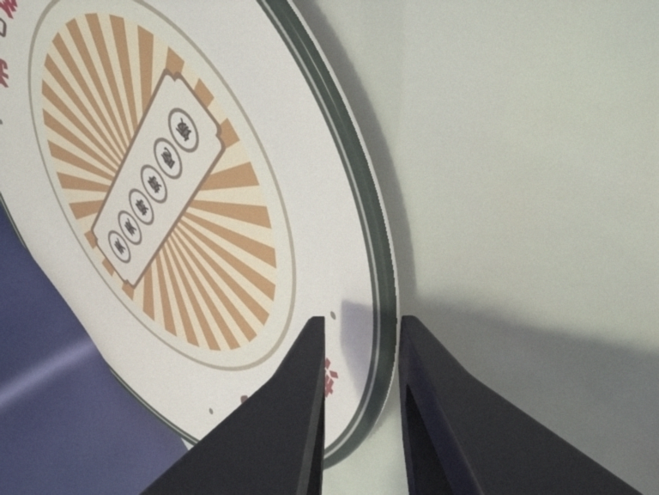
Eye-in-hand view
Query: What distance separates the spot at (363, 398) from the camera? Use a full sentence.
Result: The depth of the spot at (363, 398) is 169 millimeters.
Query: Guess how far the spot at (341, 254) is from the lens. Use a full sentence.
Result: The z-distance from the camera to the spot at (341, 254) is 154 millimeters.
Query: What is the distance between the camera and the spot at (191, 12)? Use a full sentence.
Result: The distance from the camera to the spot at (191, 12) is 157 millimeters.
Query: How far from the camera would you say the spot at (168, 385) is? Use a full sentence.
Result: From the lens, the spot at (168, 385) is about 244 millimeters away.
